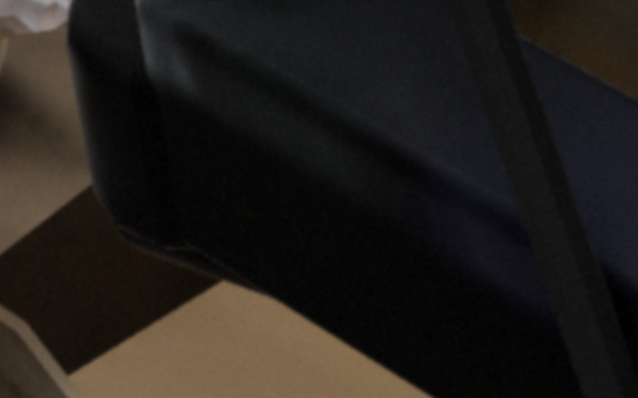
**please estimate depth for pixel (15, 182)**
roughly 109.1 cm

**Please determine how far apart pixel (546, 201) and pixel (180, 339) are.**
roughly 61.0 cm

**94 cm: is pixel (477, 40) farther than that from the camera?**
nope

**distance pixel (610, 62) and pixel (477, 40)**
roughly 61.4 cm

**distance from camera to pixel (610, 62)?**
roughly 105.4 cm

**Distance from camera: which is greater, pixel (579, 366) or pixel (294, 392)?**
pixel (294, 392)

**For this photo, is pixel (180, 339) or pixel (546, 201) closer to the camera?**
pixel (546, 201)

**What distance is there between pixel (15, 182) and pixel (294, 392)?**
roughly 9.8 cm

